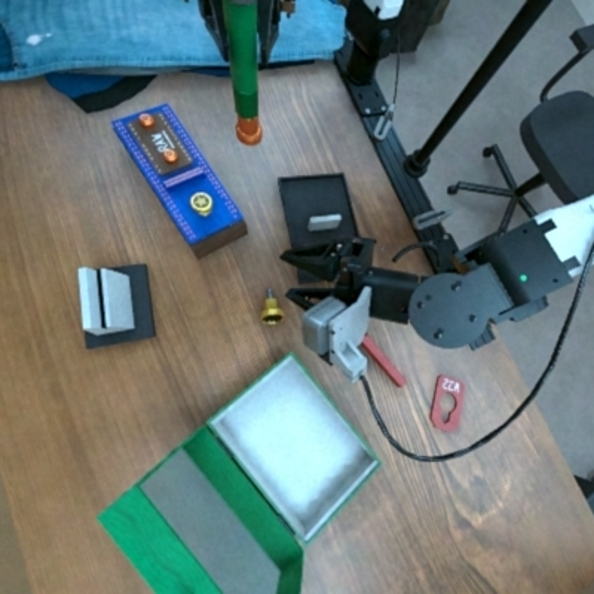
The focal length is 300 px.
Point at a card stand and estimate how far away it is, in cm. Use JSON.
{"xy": [109, 318], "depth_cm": 41.7}
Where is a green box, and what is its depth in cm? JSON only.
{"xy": [220, 550], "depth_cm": 34.5}
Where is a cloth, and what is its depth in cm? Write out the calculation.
Pixel: (134, 83)
Opposite edges: (78, 106), (152, 81)
Span in pixels = √((152 - 78)² + (106 - 81)²) = 78 px
Real span ≈ 13.2 cm
Depth = focal length · real span / span in pixels = 300 · 13.2 / 78 = 50.8 cm
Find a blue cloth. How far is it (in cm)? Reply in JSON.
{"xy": [94, 83], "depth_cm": 52.7}
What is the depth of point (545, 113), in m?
1.187
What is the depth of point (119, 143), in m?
0.527
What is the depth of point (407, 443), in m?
0.529
